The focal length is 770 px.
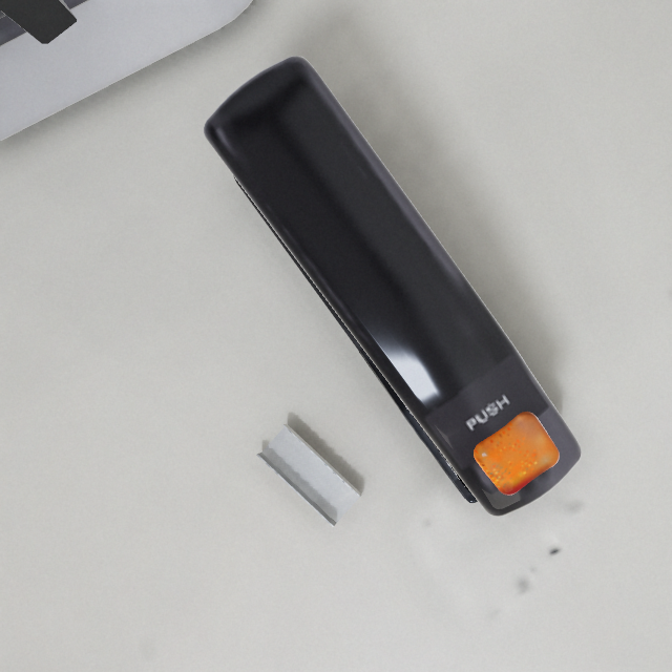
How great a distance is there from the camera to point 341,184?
17.6cm

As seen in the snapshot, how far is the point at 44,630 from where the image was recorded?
0.805ft

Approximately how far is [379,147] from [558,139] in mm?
55

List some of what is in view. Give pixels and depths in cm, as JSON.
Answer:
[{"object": "silver staple strip", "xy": [291, 459], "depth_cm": 24.0}, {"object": "black stapler", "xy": [426, 343], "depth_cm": 17.8}]

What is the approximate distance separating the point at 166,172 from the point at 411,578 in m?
0.150

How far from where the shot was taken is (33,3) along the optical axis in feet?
0.408

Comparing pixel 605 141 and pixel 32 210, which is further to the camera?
pixel 32 210

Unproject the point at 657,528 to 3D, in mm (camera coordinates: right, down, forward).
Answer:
(94, 56, 227)

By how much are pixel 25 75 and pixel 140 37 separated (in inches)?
1.38

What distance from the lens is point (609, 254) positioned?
236 mm

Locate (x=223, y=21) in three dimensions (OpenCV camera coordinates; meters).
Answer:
(-0.036, -0.099, 0.244)

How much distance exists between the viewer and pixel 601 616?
0.742 ft

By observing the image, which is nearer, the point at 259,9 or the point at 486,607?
the point at 486,607

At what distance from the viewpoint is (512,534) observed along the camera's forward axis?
0.231 meters

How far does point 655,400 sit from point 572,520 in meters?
0.043

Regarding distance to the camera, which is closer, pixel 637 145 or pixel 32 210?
pixel 637 145

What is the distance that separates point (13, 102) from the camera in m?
0.235

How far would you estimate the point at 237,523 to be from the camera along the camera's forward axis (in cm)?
24.1
